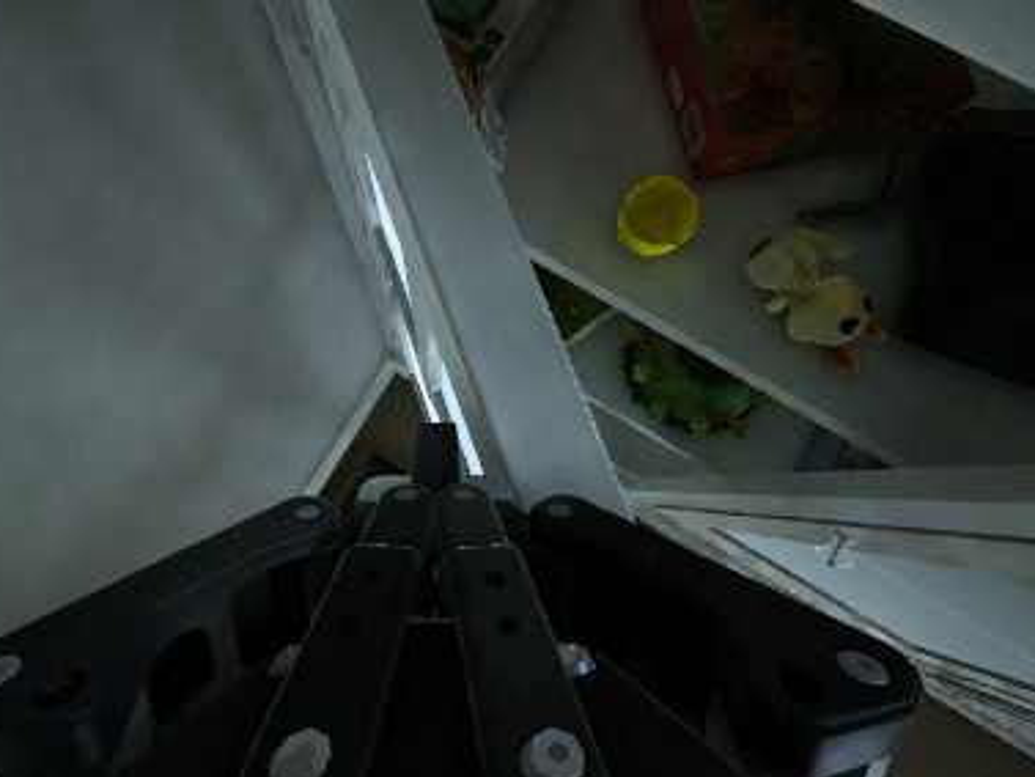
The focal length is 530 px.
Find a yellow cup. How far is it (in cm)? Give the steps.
Position in the image: (641, 223)
Opposite edges: (626, 246), (686, 187)
Span in pixels = √((686 - 626)² + (246 - 187)²) = 84 px
Real span ≈ 6.3 cm
Distance = focal length × real span / span in pixels = 530 × 6.3 / 84 = 39.8 cm
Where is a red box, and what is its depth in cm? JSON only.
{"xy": [882, 135], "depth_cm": 42.8}
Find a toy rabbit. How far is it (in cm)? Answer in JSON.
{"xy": [794, 286], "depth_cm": 38.5}
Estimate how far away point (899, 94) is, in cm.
39.4
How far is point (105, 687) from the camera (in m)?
0.065
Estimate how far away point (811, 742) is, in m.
0.061
